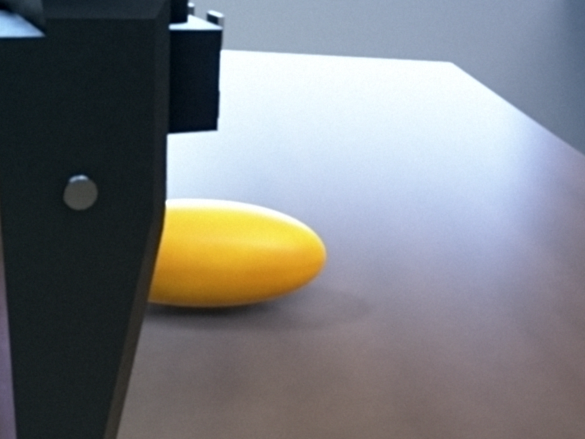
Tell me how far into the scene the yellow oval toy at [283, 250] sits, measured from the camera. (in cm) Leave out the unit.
14
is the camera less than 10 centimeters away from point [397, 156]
Nope
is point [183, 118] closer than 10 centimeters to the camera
Yep
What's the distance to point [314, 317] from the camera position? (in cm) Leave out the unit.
15
